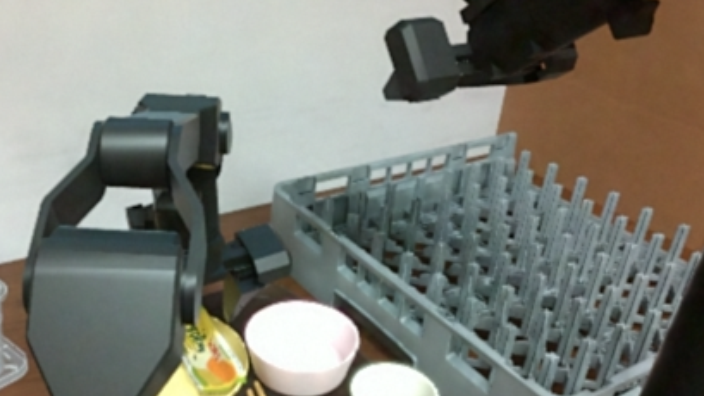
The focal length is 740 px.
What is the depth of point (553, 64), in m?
0.626
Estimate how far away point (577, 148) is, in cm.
121.9
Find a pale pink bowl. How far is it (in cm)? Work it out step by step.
Position in the image: (317, 338)
Opposite edges: (250, 350), (356, 350)
Span in pixels = 356 - 250 = 106 px
Real span ≈ 11.7 cm
Depth = focal length * real span / span in pixels = 740 * 11.7 / 106 = 81.7 cm
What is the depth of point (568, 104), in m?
1.213
